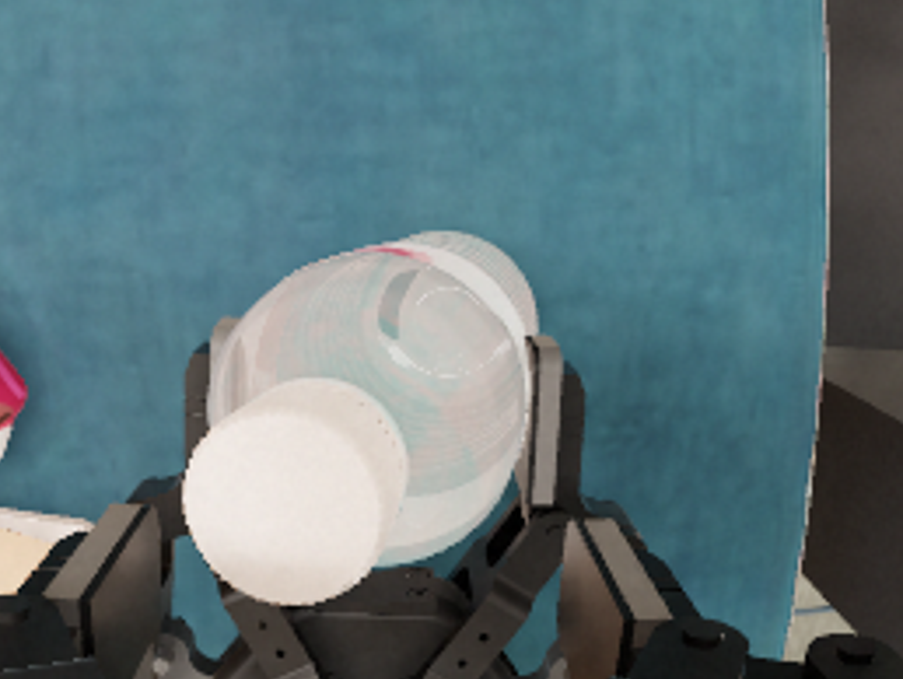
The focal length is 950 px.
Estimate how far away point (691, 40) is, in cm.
34.0
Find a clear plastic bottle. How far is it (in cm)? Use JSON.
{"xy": [432, 295], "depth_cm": 18.7}
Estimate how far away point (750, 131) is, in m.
0.34
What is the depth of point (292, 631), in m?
0.22
